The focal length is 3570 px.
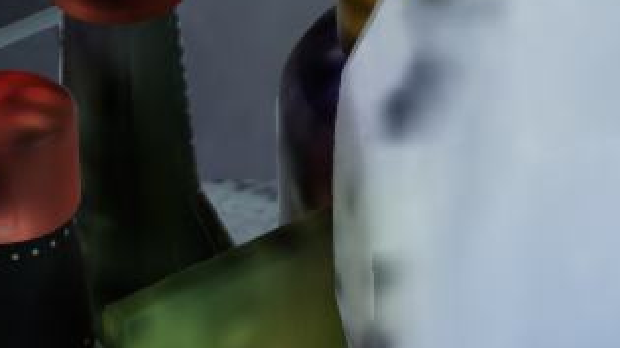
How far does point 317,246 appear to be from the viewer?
0.608 metres

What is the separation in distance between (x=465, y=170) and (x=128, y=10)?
8.5 centimetres

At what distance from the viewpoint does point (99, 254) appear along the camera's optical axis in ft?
2.185

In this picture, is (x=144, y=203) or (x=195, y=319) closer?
(x=195, y=319)

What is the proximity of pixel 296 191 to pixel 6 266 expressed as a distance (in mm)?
85

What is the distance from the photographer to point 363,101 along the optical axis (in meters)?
0.568

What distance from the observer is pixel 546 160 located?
59.1 centimetres

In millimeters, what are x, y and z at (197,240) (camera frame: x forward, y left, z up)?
(671, 21, -13)

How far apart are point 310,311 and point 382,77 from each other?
6.3cm

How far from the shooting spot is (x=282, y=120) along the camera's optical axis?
0.671 metres

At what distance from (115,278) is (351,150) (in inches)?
4.14

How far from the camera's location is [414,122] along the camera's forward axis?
571mm

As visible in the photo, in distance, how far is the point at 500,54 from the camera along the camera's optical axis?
0.572m

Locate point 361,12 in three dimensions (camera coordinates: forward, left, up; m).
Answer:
(0.650, -0.009, 0.029)

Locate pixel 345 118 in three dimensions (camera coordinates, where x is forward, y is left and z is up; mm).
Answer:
(571, -6, 9)

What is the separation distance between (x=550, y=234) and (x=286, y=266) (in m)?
0.045

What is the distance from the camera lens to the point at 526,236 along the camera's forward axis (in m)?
0.597

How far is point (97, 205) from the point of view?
0.662 m

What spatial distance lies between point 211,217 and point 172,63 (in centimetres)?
3.9

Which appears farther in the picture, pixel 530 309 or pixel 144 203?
pixel 144 203
